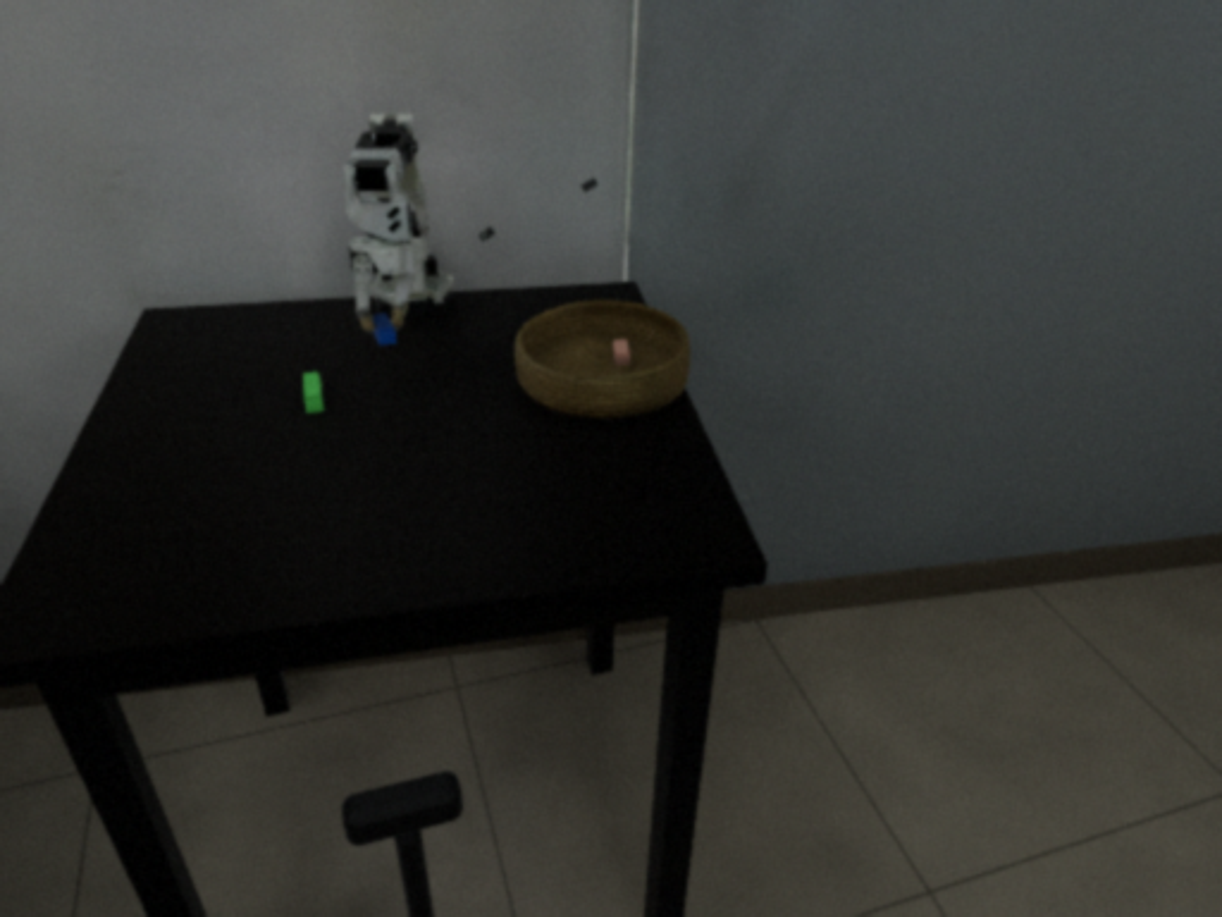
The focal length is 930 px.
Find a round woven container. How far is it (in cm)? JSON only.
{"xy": [571, 347], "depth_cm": 118.2}
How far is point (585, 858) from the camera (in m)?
1.419
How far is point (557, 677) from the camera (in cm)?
171.8
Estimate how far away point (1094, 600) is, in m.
1.923
